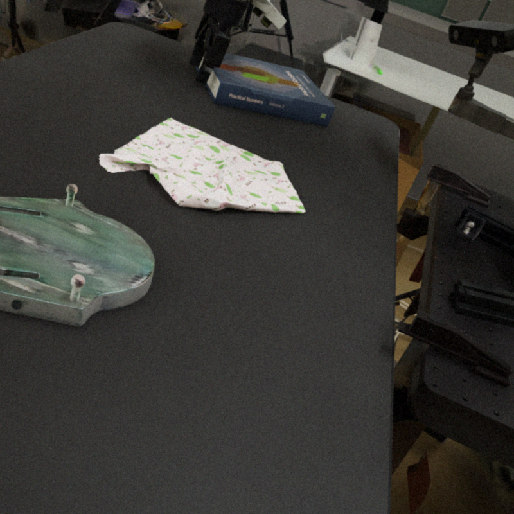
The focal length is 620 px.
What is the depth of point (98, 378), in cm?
51.2
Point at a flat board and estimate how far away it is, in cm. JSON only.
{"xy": [12, 270], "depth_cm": 56.4}
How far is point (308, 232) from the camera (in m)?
0.829
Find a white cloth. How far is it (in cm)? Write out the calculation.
Position in the image: (175, 149)
Endpoints: (128, 142), (302, 213)
Span in pixels = sqrt((302 - 128)^2 + (213 - 142)^2) = 188 px
Actual span: about 27.0 cm
Distance from the camera = focal length * actual span / span in pixels = 620 * 27.0 / 188 = 89.0 cm
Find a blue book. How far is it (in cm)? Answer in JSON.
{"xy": [297, 103], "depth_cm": 118.2}
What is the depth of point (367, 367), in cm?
62.1
